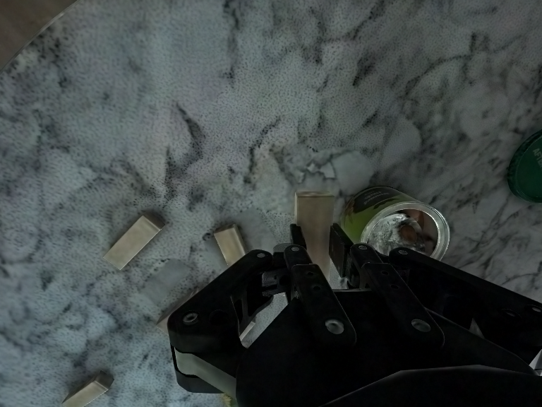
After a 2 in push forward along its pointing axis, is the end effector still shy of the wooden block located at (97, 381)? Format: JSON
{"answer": true}
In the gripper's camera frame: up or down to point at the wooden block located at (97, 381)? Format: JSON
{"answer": "down"}
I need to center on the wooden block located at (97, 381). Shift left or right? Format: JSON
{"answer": "left"}
